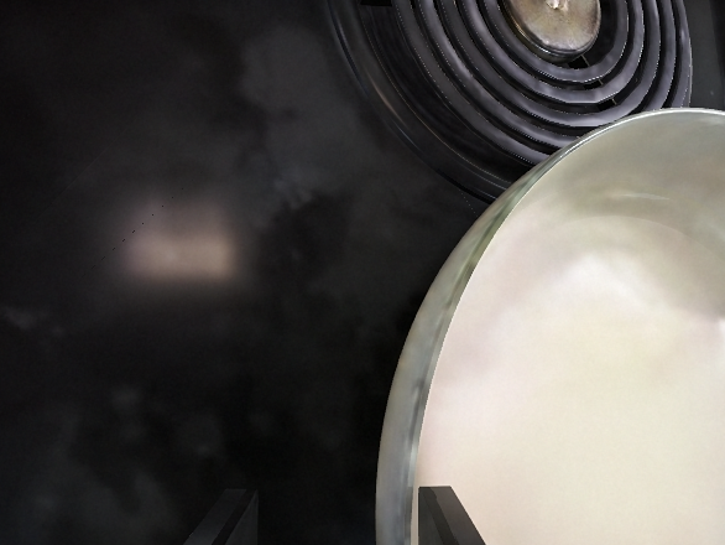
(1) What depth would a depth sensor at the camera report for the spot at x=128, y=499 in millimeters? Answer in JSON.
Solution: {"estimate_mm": 151}
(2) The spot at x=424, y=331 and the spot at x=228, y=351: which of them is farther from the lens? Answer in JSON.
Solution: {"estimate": "spot at x=228, y=351"}
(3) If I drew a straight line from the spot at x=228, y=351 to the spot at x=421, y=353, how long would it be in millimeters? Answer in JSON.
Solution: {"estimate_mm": 77}
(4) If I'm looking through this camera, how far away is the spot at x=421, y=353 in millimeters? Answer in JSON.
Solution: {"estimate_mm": 130}
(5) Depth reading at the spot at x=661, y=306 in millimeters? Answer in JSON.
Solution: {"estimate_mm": 223}
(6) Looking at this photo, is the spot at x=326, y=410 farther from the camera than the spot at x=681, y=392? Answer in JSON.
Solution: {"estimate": false}
